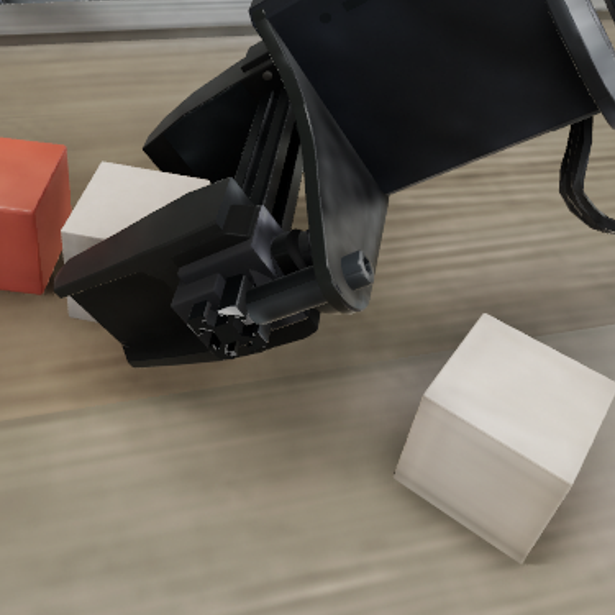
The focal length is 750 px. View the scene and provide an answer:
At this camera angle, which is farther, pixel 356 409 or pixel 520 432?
pixel 356 409

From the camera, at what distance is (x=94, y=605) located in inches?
5.49

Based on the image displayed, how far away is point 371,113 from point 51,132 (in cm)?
14.4

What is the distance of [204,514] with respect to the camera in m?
0.155

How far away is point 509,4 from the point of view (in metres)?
0.117

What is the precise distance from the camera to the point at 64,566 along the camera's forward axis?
0.470 ft

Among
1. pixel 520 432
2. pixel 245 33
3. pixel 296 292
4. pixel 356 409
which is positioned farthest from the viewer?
pixel 245 33

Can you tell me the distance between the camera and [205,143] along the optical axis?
19.0 cm

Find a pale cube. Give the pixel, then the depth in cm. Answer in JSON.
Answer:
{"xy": [496, 446], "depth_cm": 14.4}

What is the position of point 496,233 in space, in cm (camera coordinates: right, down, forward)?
(5.6, -2.3, 23.2)

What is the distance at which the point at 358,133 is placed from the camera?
0.137 meters

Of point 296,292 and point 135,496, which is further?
point 135,496

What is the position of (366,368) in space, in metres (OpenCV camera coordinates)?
(0.014, 0.014, 0.187)

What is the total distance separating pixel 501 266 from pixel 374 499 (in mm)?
88

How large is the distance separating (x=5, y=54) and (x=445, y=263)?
0.183 meters

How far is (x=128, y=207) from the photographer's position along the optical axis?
0.172 metres

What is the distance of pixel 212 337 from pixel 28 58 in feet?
0.636

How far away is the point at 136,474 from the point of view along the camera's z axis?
0.519ft
